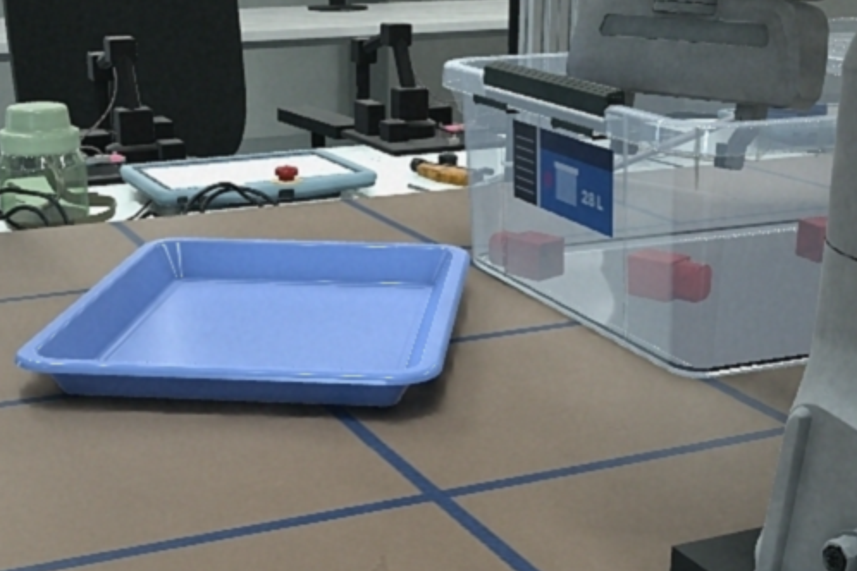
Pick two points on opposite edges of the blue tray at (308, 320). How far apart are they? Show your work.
True span ≈ 26.6 cm
Opposite edges: (58, 316), (452, 326)
Span in the image = √((452 − 58)² + (326 − 316)²) = 394 px
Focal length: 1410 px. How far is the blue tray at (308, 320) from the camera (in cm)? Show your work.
Distance from the camera = focal length × true span / span in the image = 1410 × 26.6 / 394 = 95.2 cm
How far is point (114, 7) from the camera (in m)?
2.69
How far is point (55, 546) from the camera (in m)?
0.69
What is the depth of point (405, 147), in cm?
214.8
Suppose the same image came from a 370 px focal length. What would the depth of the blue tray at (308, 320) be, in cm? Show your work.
Distance from the camera = focal length × true span / span in the image = 370 × 26.6 / 394 = 25.0 cm
